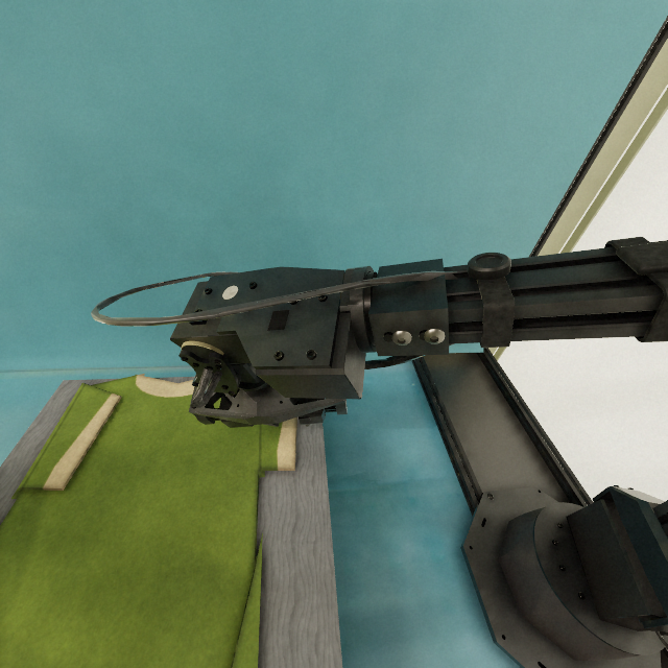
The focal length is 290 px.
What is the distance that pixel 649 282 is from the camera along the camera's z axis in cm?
11.1

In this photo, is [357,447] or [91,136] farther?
[357,447]

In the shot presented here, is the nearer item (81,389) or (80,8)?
(80,8)

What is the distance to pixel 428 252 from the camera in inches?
19.38

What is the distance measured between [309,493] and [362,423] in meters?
0.207

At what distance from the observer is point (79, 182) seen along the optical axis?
1.224 feet

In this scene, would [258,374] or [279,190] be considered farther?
[279,190]

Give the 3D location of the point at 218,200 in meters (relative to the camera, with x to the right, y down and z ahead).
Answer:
(-0.162, -0.186, 0.406)

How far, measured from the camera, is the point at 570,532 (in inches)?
12.78

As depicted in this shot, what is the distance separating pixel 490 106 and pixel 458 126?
40mm

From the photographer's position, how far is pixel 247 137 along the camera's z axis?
0.361 metres

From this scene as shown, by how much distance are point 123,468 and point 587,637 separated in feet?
1.626

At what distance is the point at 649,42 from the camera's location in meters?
0.338

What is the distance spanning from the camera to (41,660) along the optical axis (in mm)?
220

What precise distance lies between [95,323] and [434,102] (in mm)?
628

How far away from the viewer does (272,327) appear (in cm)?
14.4

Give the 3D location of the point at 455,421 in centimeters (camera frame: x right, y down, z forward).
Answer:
(22.5, 16.1, 53.7)
